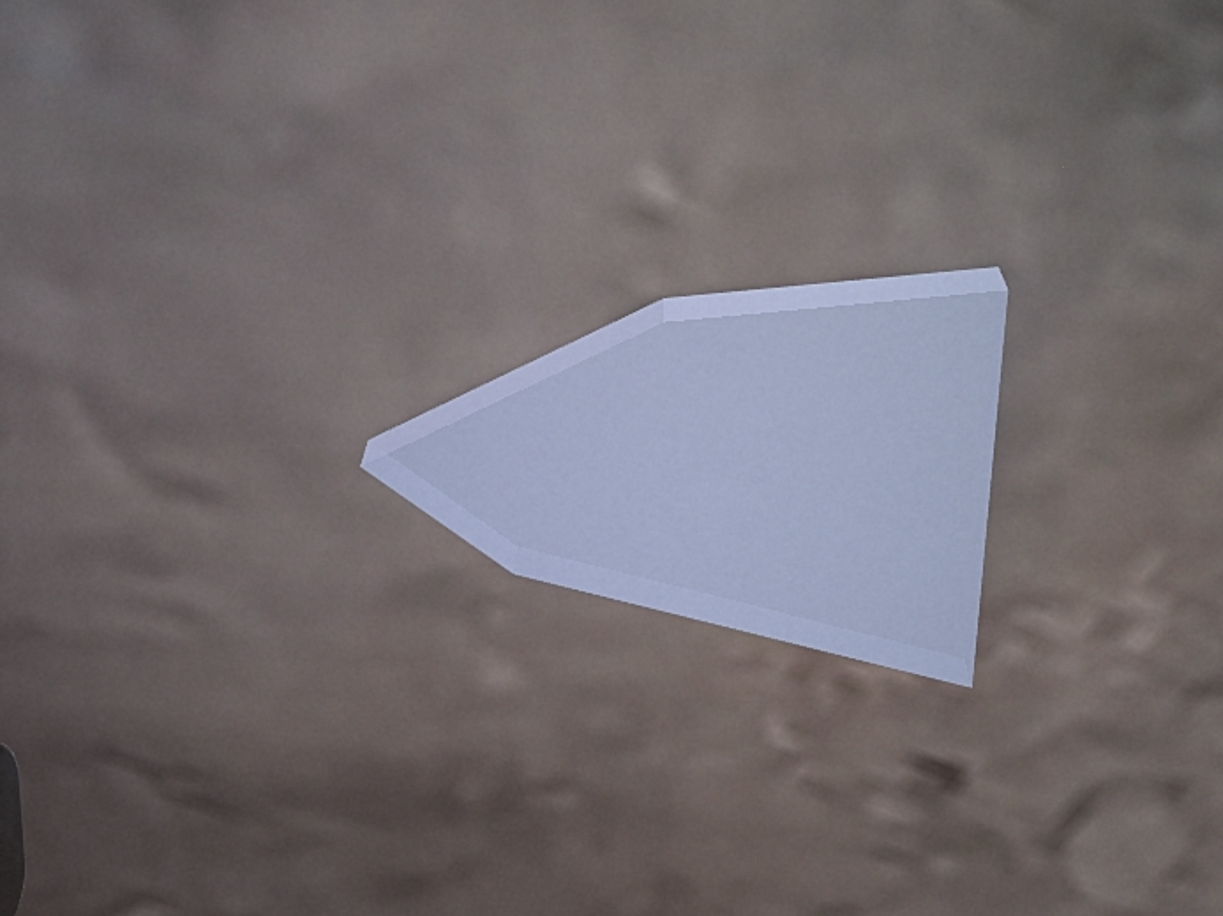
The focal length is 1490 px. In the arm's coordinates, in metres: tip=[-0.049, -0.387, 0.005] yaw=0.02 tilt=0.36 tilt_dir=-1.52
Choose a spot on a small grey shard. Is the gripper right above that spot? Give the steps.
Small grey shard: pixel (816, 408)
Where the gripper would land: (684, 280)
Offset right in the picture ≈ 0.014 m
Offset up in the picture ≈ -0.012 m
Picture right, in the arm's axes = (cos(yaw), sin(yaw)) = (cos(0.02), sin(0.02)) = (1.000, 0.020)
Picture up, in the arm's axes = (-sin(yaw), cos(yaw)) = (-0.020, 1.000)
Move = offset right × picture right + offset up × picture up = 0.014 × (1.000, 0.020) + (-0.012) × (-0.020, 1.000) = (0.014, -0.012) m
Goal = tip + move = (-0.049, -0.387) + (0.014, -0.012) = (-0.035, -0.399) m
Length of the move = √(0.014² + (-0.012)²) = 0.018 m
Lined up (within 0.02 m)? 0.018 < 0.02, so yes
